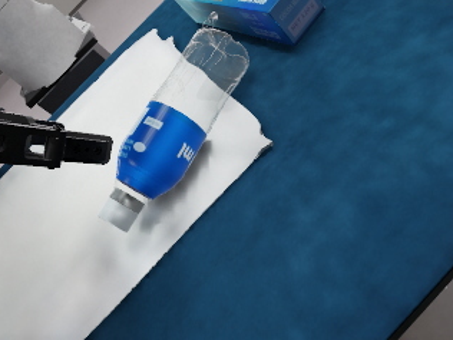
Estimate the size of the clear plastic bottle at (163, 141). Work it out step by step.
Physical span ≈ 18.0 cm
Edge pixels: (123, 205), (230, 37)
Span in the image = sqrt((230 - 123)^2 + (205 - 37)^2) = 199 px
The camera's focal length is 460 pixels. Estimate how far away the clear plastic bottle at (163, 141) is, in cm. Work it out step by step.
Distance from the camera = focal length * physical span / span in the image = 460 * 18.0 / 199 = 41.6 cm
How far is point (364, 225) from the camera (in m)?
0.295
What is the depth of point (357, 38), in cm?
40.8
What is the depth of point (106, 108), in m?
0.618
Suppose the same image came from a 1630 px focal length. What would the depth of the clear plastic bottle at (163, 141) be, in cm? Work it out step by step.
Distance from the camera = focal length * physical span / span in the image = 1630 * 18.0 / 199 = 147.4 cm
